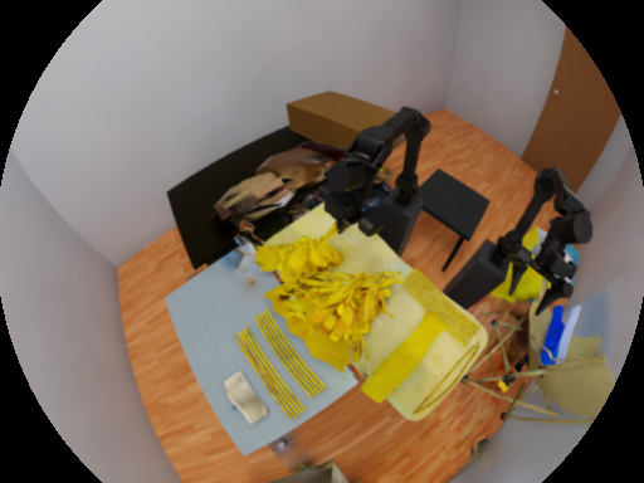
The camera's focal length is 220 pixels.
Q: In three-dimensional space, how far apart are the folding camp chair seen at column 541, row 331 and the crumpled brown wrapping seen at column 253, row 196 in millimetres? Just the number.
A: 1345
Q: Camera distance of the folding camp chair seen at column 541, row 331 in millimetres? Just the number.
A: 580
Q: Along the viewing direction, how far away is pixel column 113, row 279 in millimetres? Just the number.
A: 1190
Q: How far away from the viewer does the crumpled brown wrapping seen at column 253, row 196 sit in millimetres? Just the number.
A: 808
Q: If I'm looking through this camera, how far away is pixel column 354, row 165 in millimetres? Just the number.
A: 420
